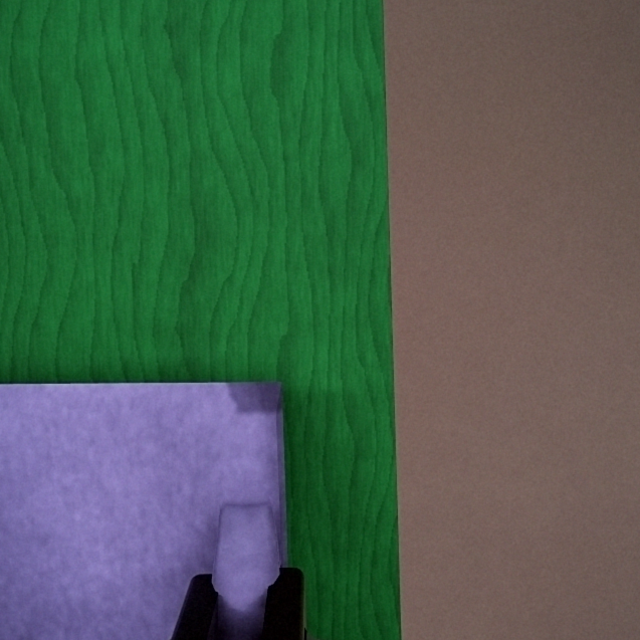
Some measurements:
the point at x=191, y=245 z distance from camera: 182mm
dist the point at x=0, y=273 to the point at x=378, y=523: 101mm
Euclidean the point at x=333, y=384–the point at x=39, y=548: 72mm
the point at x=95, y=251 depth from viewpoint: 181mm
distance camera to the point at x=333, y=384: 186mm
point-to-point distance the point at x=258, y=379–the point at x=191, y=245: 33mm
